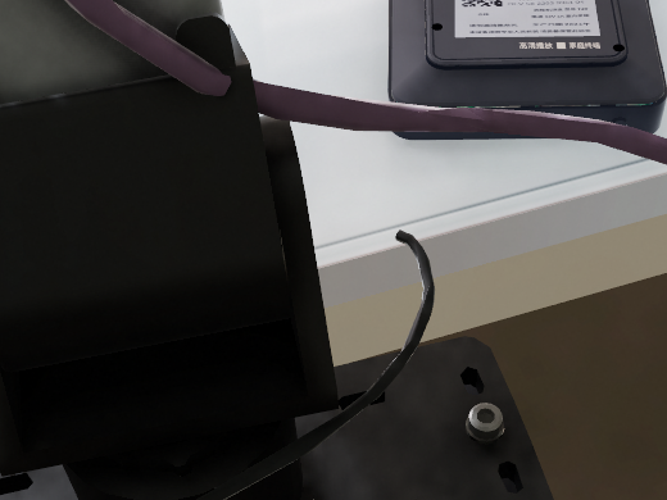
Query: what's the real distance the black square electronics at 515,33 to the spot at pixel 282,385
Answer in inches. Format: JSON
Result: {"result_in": 9.6}
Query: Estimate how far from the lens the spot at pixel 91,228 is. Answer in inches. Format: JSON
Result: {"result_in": 9.4}
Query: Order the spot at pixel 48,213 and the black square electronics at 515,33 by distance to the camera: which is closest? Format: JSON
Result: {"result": "spot at pixel 48,213"}
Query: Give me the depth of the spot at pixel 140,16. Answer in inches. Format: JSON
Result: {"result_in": 9.1}
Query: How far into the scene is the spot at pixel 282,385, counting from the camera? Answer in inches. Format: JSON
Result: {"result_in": 10.8}
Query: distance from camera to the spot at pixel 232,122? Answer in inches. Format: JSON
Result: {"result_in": 9.3}
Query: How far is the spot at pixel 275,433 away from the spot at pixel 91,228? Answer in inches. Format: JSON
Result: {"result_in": 3.0}
